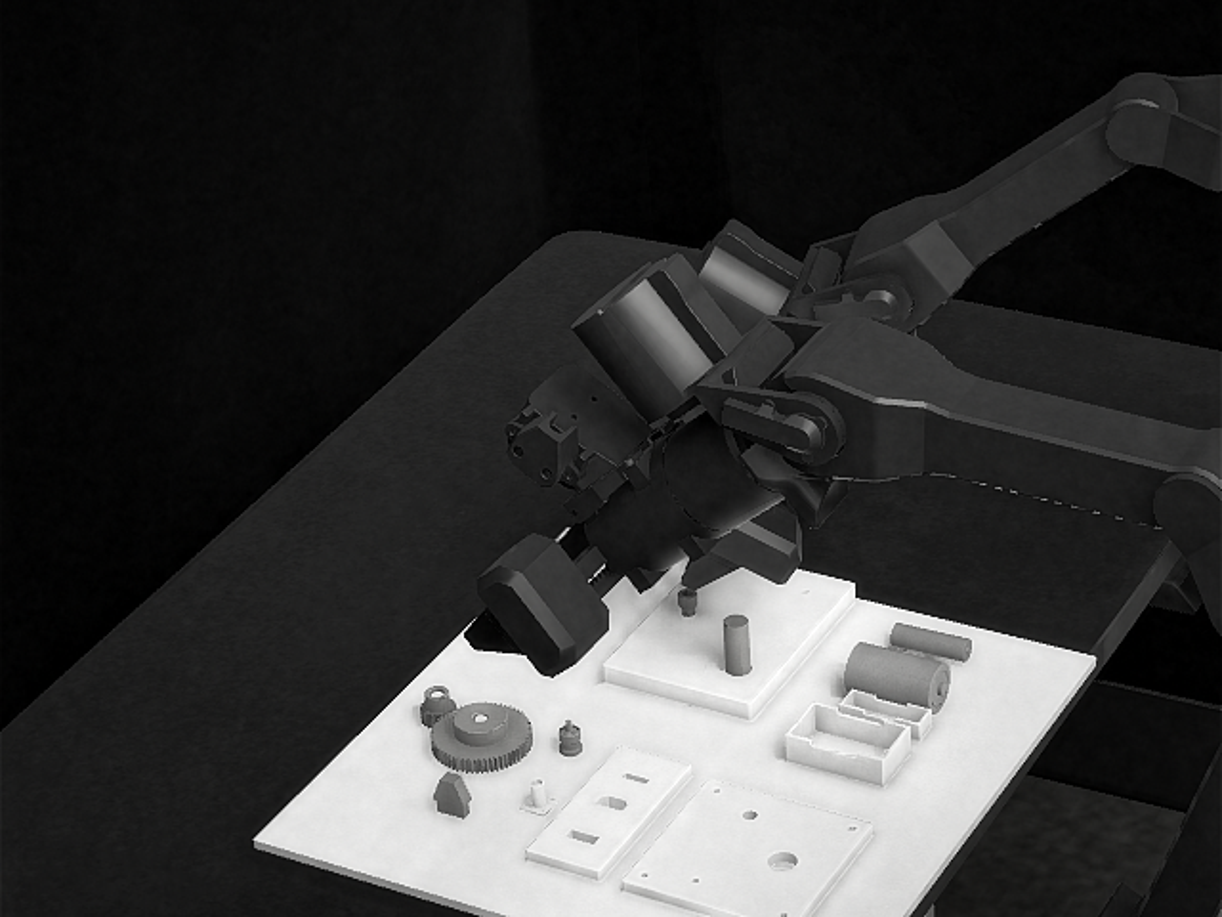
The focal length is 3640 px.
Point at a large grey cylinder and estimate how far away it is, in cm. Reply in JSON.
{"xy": [925, 677], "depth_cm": 222.8}
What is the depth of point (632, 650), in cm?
230.1
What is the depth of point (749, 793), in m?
2.172
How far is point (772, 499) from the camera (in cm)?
176.0
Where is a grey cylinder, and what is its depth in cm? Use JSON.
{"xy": [904, 637], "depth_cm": 230.0}
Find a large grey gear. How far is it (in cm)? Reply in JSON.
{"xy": [480, 746], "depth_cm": 222.6}
